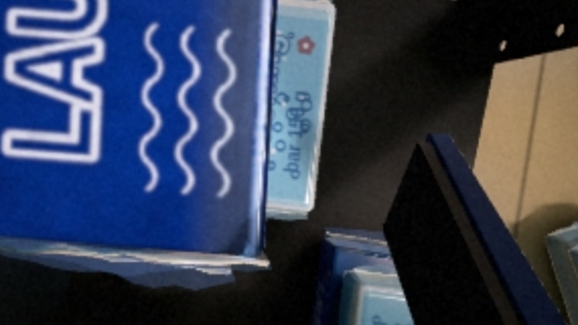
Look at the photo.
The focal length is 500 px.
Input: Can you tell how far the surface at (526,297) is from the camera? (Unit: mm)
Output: 71 millimetres
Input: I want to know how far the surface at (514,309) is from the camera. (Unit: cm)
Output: 7.1 centimetres
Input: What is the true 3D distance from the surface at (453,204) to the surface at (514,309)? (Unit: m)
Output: 0.017 metres
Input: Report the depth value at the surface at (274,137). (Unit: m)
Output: 0.227 metres
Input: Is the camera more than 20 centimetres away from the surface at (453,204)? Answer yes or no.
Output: no
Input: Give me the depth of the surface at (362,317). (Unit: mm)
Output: 271 millimetres
